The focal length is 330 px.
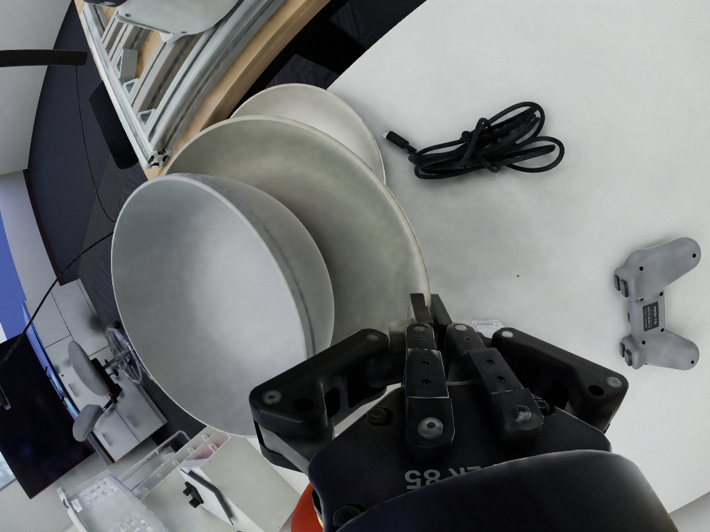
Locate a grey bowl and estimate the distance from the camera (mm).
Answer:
(215, 292), 245 mm

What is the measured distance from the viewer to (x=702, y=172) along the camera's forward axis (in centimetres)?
18.5

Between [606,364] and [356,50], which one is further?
[356,50]

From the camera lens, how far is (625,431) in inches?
11.32

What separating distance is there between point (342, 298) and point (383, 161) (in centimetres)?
17.0

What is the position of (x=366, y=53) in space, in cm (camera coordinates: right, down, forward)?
(1.2, -22.3, 29.3)

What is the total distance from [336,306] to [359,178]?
0.089 metres

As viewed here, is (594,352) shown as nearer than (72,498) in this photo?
Yes

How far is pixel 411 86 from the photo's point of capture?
0.288 metres

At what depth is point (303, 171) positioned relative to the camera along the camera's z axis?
202mm

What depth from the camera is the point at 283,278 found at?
5.40 inches

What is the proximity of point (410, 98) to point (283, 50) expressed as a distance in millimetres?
196

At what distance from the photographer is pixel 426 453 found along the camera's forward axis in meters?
0.065

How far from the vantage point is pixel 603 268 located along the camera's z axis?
0.263 metres

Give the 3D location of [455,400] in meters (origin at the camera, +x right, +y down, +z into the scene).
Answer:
(0.030, 0.040, 0.088)

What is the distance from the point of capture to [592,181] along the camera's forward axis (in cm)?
24.6

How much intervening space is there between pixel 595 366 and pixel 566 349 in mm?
263

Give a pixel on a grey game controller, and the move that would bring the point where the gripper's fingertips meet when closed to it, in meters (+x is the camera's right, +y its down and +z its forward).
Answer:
(665, 258), offset (0.247, -0.032, 0.030)

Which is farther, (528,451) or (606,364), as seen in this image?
(606,364)
